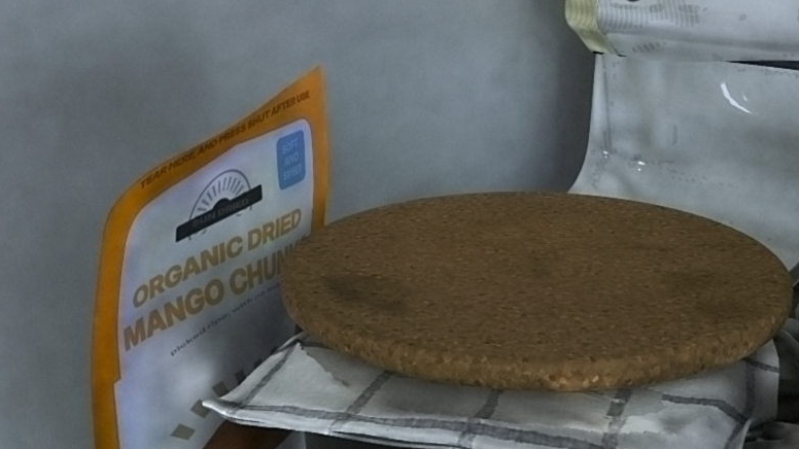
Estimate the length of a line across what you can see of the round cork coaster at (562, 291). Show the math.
True size ≈ 17.2 cm
Edges: (281, 291), (792, 291)
Apparent size = 792 − 281 = 511 px
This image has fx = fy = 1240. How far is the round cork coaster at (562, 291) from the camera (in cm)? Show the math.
Depth = focal length × true size / apparent size = 1240 × 17.2 / 511 = 41.7 cm
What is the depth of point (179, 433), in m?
0.47
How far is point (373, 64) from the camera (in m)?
0.68
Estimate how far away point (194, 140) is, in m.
0.59
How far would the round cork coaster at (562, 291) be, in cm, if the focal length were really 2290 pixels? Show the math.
Depth = focal length × true size / apparent size = 2290 × 17.2 / 511 = 77.1 cm
